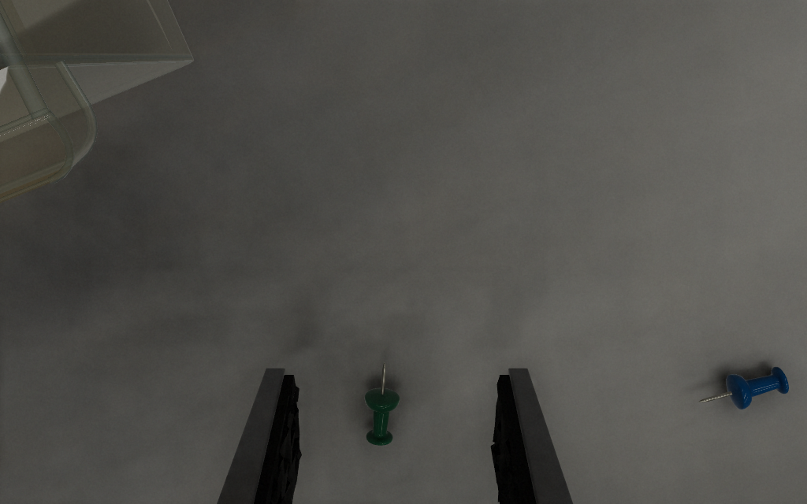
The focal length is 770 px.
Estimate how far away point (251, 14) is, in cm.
17.9
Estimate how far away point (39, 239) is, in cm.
19.2
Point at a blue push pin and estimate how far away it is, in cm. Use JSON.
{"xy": [745, 393], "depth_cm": 19.0}
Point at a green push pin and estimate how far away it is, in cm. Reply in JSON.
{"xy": [387, 404], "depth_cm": 19.2}
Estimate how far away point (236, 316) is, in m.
0.197
